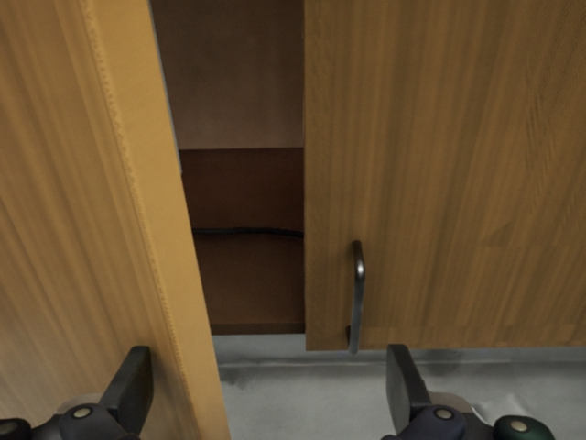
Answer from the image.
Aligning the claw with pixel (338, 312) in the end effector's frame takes 4.8 cm to the right and 8.9 cm down.
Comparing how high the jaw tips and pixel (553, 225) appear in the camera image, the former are lower.
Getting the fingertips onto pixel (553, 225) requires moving 20.6 cm to the right, 0.1 cm up and 19.2 cm forward.
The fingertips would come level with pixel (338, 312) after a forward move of 23.1 cm.
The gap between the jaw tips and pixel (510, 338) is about 34.8 cm.
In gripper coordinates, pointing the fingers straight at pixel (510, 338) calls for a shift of 21.0 cm to the right and 12.3 cm down.
